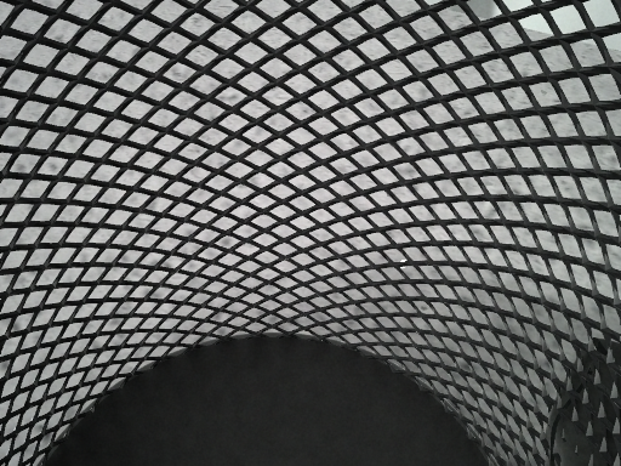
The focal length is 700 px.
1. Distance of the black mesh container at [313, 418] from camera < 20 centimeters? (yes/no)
yes
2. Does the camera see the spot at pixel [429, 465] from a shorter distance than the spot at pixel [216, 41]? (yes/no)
yes
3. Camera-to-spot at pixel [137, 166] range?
9.7 centimeters
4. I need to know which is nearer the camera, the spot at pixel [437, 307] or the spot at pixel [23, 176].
the spot at pixel [23, 176]
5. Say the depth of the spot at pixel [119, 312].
17.3 centimeters
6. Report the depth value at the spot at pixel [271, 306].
17.4 centimeters
